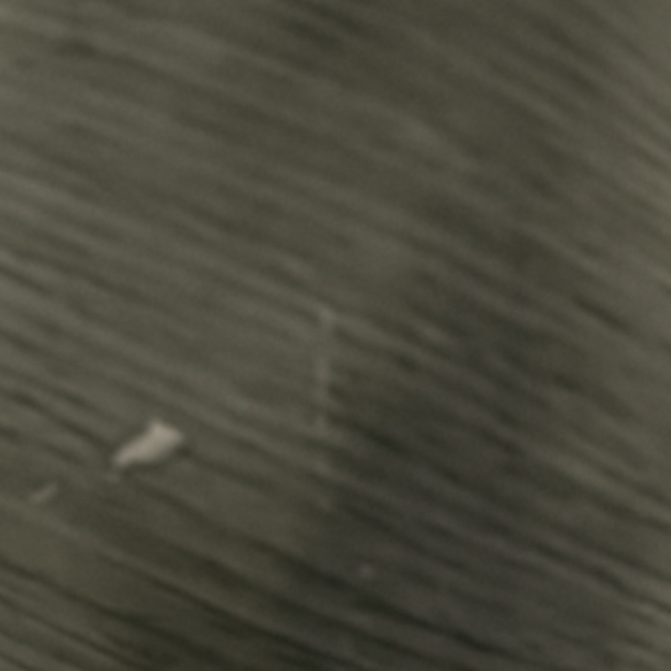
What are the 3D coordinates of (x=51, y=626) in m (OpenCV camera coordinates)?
(-0.032, 0.032, 0.072)

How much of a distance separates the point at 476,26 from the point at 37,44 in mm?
41

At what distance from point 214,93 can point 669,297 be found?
1.84 inches

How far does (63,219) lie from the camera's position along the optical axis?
66 mm

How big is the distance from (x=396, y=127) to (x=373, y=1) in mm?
12

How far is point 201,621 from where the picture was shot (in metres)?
0.072

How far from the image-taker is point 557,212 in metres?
0.065

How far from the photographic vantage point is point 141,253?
0.217 ft

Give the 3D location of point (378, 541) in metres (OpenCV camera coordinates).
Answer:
(0.004, 0.020, 0.070)

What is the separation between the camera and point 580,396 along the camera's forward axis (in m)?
0.068

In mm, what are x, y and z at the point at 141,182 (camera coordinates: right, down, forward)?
(-18, -15, 65)

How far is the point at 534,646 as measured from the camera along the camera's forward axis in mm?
72

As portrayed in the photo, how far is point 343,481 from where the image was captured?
0.069m

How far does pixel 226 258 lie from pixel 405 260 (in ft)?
0.053

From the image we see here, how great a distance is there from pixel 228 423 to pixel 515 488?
0.029 m

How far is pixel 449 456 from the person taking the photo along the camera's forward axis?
0.226ft

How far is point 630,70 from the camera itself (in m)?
0.063

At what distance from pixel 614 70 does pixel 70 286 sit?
55 millimetres
